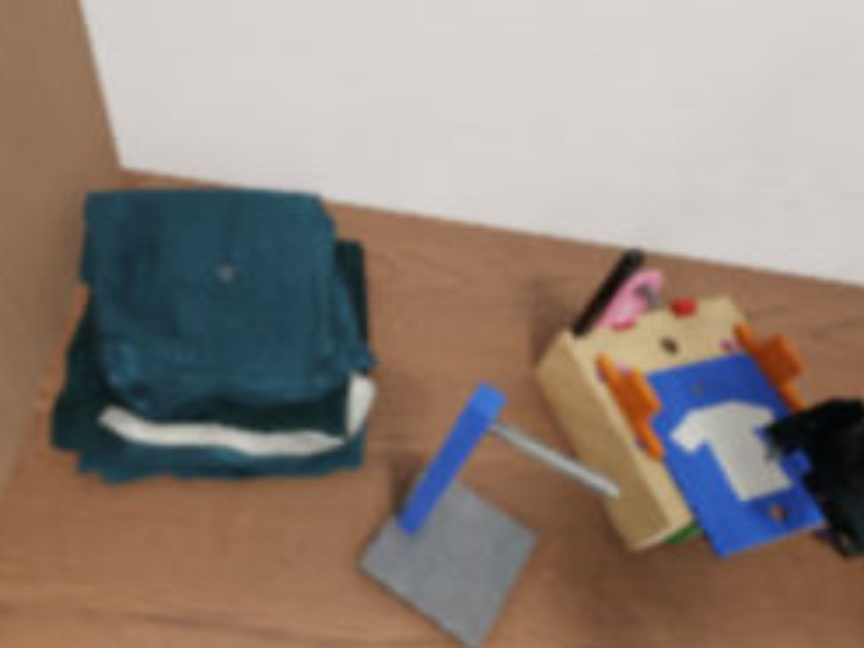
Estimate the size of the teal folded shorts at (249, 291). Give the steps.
Real size ≈ 24.5 cm
Opposite edges: (95, 308), (341, 282)
Apparent size = √((341 - 95)² + (308 - 282)²) = 247 px
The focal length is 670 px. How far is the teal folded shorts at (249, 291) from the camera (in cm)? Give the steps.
Distance from the camera = focal length × real size / apparent size = 670 × 24.5 / 247 = 66.5 cm
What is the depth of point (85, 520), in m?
0.61
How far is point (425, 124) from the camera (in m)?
0.76
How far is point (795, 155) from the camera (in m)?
0.77
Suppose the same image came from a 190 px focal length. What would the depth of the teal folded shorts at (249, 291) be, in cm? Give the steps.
Distance from the camera = focal length × real size / apparent size = 190 × 24.5 / 247 = 18.8 cm
